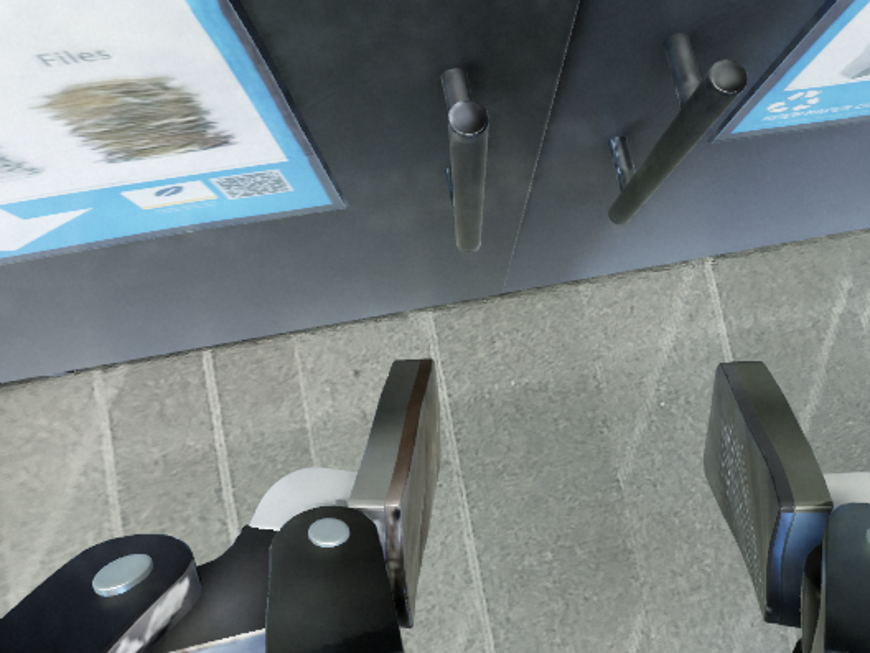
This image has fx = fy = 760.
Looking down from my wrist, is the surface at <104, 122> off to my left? yes
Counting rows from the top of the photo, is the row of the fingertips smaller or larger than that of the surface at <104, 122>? larger
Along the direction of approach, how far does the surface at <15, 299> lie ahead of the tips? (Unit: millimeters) 272
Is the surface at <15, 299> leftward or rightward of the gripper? left
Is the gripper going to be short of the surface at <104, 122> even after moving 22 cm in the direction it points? no
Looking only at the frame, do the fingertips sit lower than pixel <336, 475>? no
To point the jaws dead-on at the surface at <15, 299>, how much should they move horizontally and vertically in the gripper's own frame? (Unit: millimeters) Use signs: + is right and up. -292, -103
